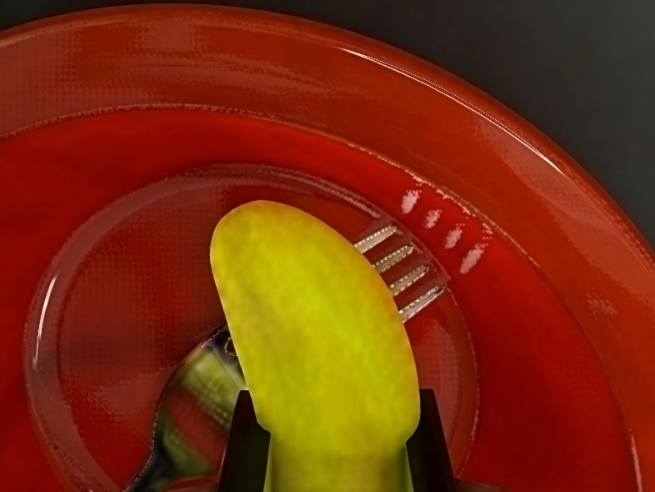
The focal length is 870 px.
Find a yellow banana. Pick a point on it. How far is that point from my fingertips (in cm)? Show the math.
Where the fingertips would meet: at (337, 434), depth: about 16.6 cm
Yellow banana: at (339, 410), depth: about 14.0 cm
Ahead = object depth - fingertip depth = 14.0 - 16.6 = -2.6 cm
Right of the fingertips: about 0.0 cm
Down from the fingertips: about -1.2 cm
Distance = sqrt(ahead^2 + right^2 + down^2) = sqrt((-2.6)^2 + 0.0^2 + (-1.2)^2) = 2.9 cm
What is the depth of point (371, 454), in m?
0.14
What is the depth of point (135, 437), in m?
0.21
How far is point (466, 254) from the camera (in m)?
0.17
